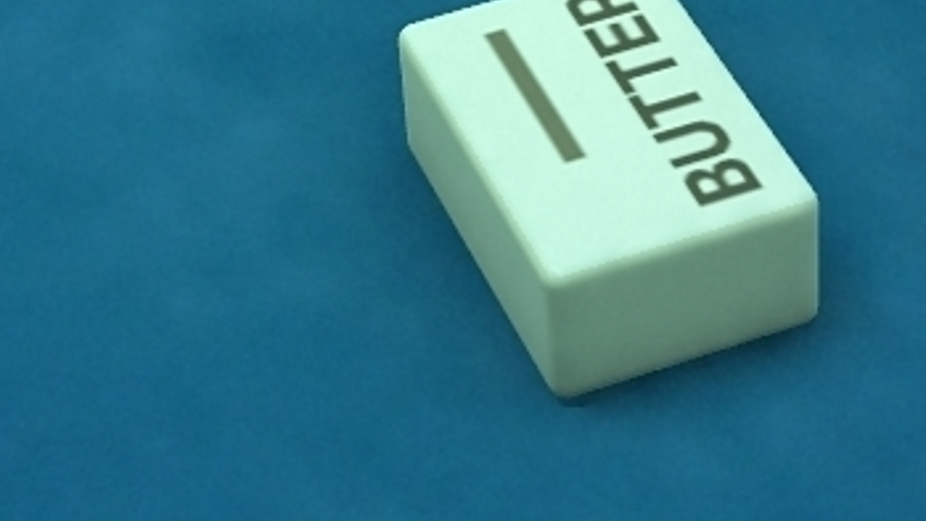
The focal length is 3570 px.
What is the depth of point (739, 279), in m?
0.313
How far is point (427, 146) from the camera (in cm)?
33.4
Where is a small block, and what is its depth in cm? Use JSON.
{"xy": [601, 210], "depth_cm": 31.1}
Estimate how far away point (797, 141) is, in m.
0.341
